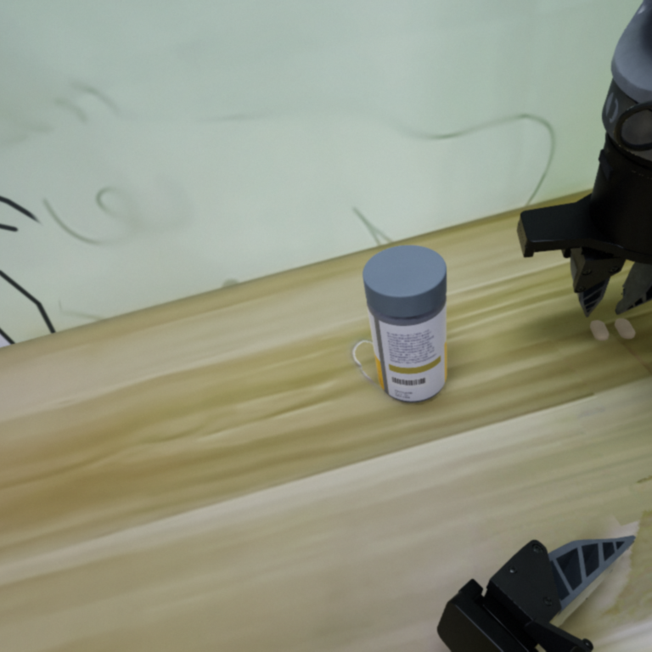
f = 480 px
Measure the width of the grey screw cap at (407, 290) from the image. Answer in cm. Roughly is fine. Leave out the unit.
5
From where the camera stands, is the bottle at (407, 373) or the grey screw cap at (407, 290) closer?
grey screw cap
